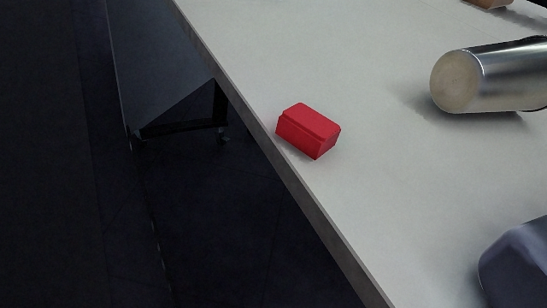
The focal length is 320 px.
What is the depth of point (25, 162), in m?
1.083
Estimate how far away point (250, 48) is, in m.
0.272
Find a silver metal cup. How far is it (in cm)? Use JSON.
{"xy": [504, 74], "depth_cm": 21.9}
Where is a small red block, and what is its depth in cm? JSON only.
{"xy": [318, 131], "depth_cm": 17.4}
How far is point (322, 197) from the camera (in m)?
0.160
